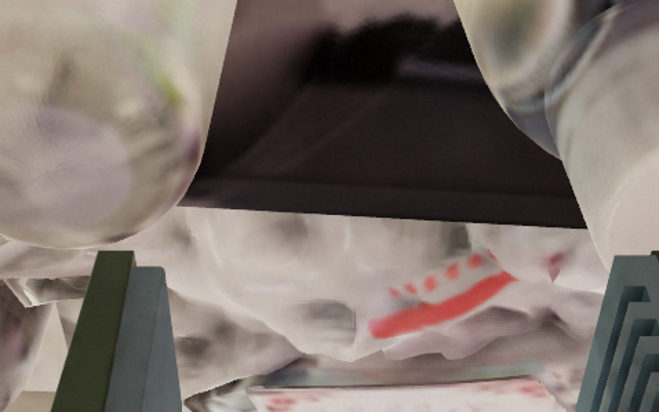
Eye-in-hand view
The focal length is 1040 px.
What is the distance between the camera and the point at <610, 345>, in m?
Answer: 0.104 metres
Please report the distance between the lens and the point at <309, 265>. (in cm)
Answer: 30.5 centimetres
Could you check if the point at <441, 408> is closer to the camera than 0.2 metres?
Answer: Nope
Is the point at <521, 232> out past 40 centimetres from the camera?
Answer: Nope
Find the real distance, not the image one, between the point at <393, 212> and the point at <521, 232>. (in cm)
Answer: 6.7 centimetres
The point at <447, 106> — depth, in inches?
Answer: 9.5 inches
